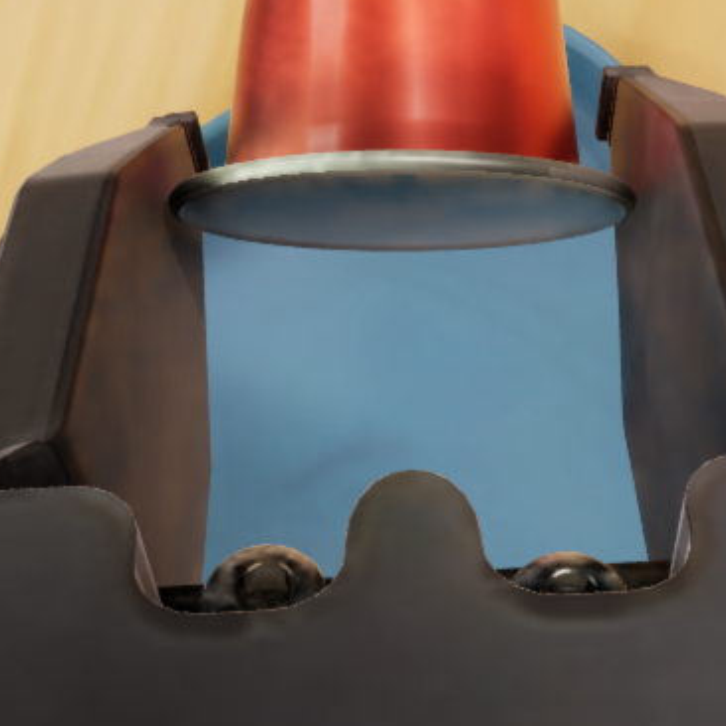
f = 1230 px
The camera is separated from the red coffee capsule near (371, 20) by 8.9 cm.
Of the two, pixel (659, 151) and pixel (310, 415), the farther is pixel (310, 415).
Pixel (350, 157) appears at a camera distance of 8.3 cm.
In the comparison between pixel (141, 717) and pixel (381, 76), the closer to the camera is pixel (141, 717).
